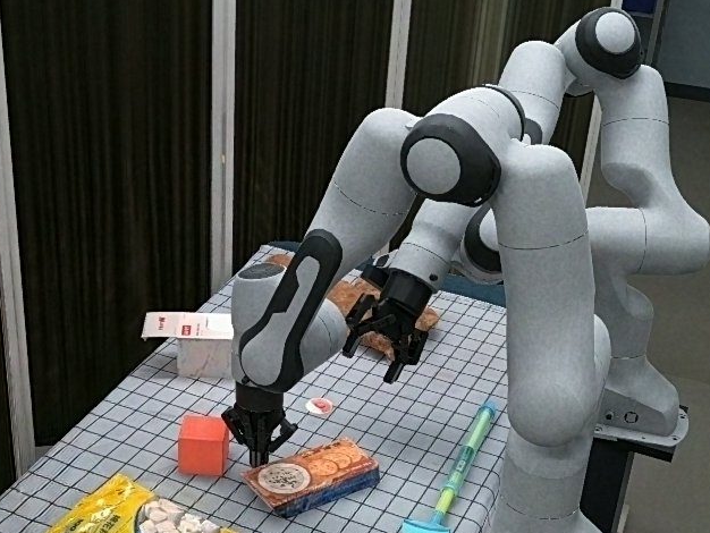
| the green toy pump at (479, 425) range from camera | 1.87m |
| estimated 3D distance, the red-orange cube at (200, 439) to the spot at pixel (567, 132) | 1.41m |
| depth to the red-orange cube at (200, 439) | 1.70m |
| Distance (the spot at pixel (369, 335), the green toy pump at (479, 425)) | 0.33m |
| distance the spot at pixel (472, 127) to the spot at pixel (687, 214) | 0.68m |
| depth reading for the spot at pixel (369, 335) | 2.10m |
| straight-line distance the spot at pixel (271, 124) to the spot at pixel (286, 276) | 1.13m |
